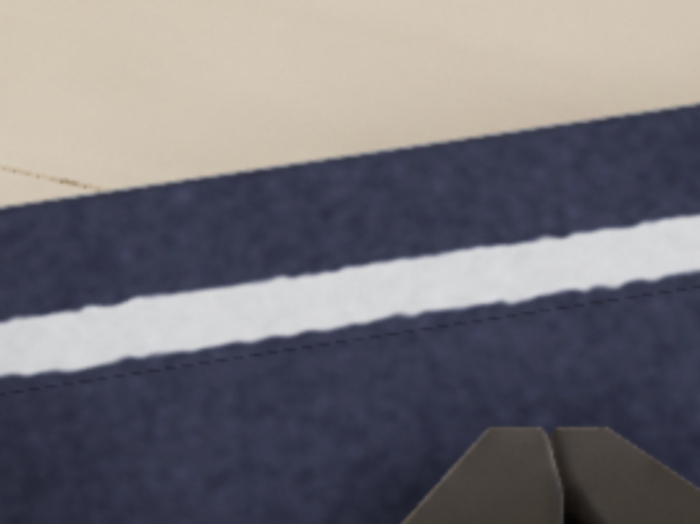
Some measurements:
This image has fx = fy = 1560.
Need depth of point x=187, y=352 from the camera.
126 mm
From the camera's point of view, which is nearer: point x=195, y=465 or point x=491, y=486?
point x=491, y=486
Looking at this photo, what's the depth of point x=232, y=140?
171 mm
